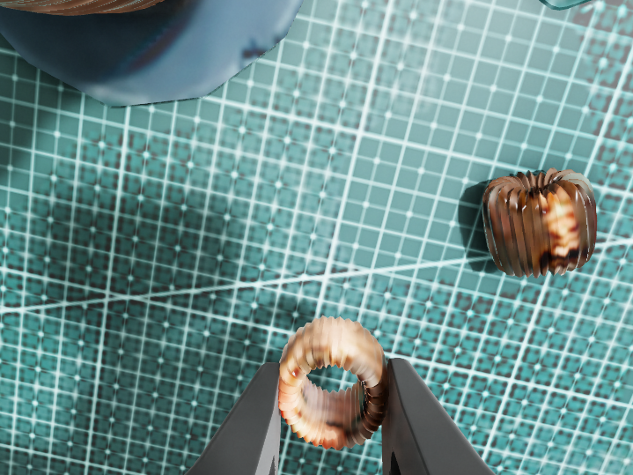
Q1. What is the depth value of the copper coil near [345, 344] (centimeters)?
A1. 10.1 centimeters

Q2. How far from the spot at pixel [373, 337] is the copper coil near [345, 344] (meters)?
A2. 0.011 meters

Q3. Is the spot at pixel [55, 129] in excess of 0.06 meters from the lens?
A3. yes

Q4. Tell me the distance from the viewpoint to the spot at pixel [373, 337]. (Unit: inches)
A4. 4.4 inches

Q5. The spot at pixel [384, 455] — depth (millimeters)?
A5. 106 millimeters

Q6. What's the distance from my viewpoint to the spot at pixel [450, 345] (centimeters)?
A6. 15.6 centimeters

